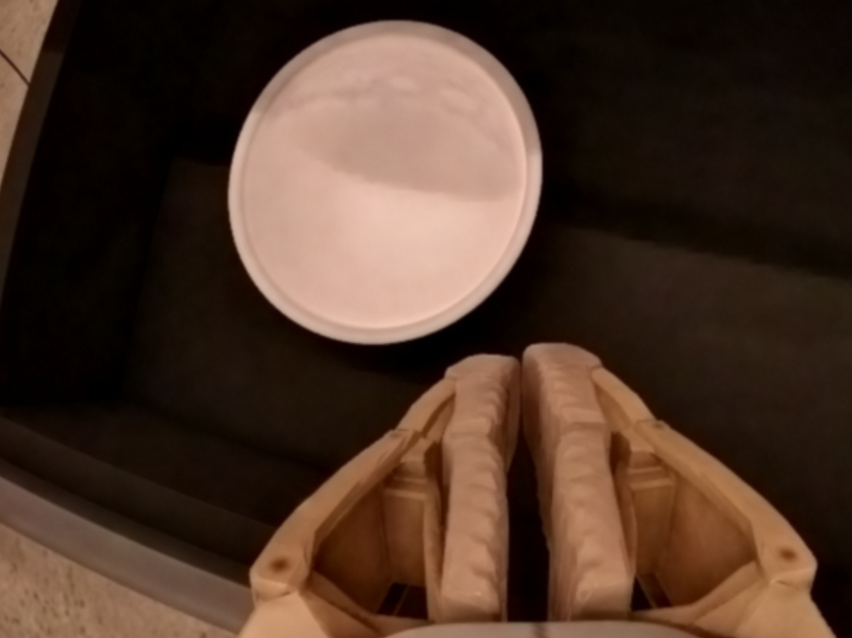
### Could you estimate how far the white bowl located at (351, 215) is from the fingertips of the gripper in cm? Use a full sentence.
Distance from the claw tips to the white bowl located at (351, 215) is estimated at 17.8 centimetres.

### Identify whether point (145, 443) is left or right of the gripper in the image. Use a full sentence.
The side of the gripper that point (145, 443) is on is the left.

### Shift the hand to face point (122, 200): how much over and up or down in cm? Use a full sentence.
For the TCP to aim directly at point (122, 200), the required in-plane correction is 19.0 centimetres to the left and 0.2 centimetres up.

